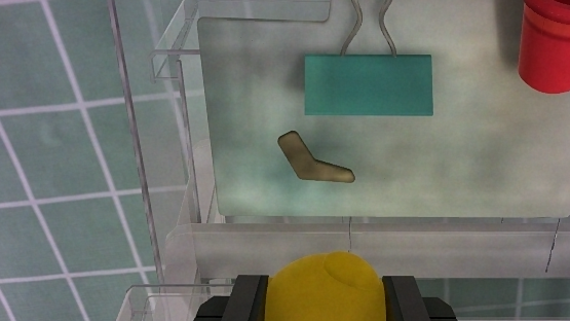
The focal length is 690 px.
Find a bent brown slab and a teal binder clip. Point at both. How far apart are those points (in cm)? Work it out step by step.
Bent brown slab: pixel (297, 155), depth ≈ 22.7 cm
Teal binder clip: pixel (334, 81), depth ≈ 20.5 cm
Gap across the image ≈ 2.3 cm
Depth gap = 22.7 - 20.5 = 2.2 cm
Distance = √(gap across the image² + depth gap²) = √(2.3² + 2.2²) = 3.2 cm
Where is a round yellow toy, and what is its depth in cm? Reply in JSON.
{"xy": [308, 316], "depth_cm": 14.0}
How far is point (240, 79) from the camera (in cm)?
21.3
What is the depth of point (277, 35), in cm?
20.5
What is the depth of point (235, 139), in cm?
22.6
